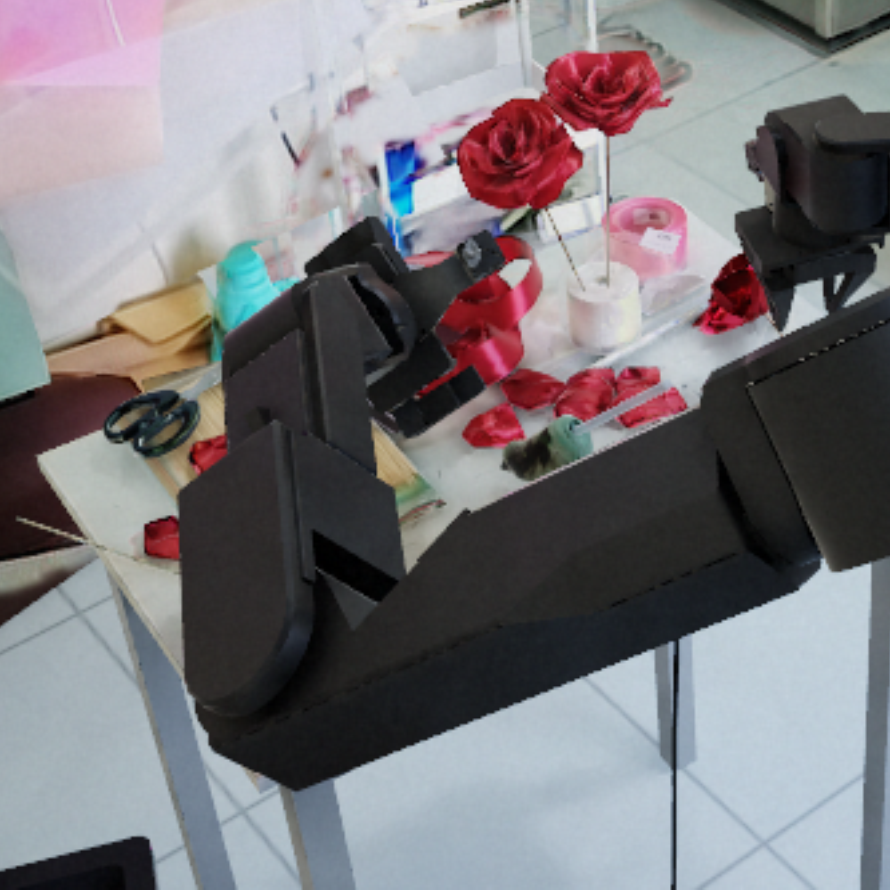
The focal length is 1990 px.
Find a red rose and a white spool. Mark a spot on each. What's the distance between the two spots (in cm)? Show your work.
Red rose: pixel (618, 78), depth ≈ 151.0 cm
White spool: pixel (610, 319), depth ≈ 160.5 cm
Offset across the image ≈ 18.1 cm
Depth offset = 160.5 − 151.0 = 9.5 cm
Distance = √(offset across the image² + depth offset²) = √(18.1² + 9.5²) = 20.4 cm
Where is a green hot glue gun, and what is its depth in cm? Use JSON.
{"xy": [519, 458], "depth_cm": 145.8}
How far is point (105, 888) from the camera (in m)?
1.545
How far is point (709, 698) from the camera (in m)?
2.279
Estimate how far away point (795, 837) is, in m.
2.118
